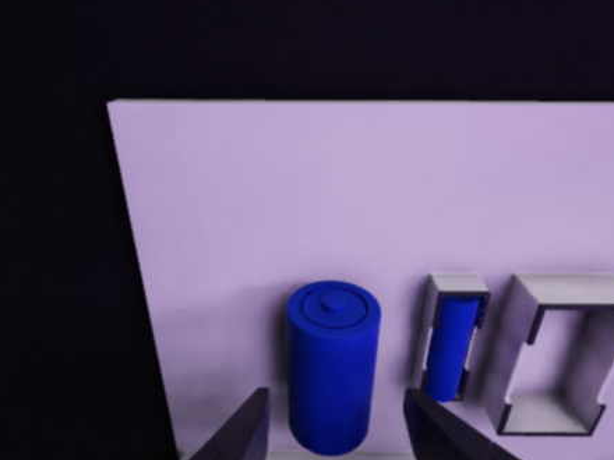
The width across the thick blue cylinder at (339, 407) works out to 0.03 metres.
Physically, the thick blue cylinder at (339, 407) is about 0.07 metres in length.
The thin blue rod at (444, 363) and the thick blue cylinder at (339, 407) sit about 0.05 metres from each other.
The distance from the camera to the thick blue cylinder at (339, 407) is 0.14 metres.
